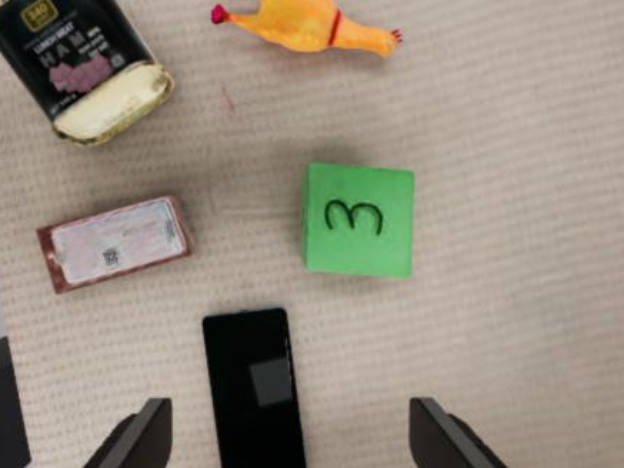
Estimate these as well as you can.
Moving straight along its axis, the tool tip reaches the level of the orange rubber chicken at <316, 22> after 122 mm.
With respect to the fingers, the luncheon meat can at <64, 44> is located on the left.
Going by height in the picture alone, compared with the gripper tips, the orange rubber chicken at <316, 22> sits higher.
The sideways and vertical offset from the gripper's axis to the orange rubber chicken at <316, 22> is 24 mm to the right and 221 mm up.
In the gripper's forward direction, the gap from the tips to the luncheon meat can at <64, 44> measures 104 mm.
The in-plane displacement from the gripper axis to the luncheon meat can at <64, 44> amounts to 152 mm to the left and 195 mm up.
